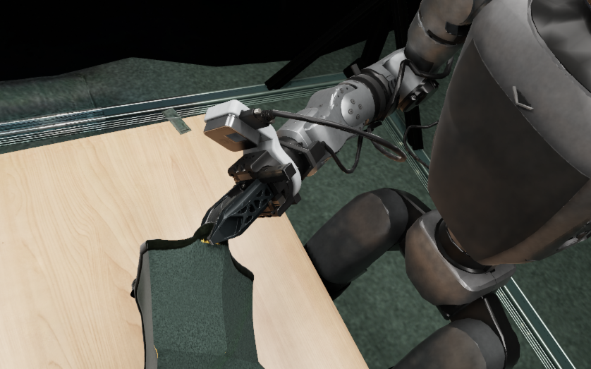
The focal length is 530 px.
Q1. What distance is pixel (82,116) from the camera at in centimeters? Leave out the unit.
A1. 164.6

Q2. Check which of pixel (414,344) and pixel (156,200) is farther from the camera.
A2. pixel (414,344)

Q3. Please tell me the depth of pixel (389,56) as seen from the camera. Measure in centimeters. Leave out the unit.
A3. 66.7

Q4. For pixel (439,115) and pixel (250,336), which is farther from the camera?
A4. pixel (439,115)

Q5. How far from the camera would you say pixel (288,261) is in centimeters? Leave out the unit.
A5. 77.2

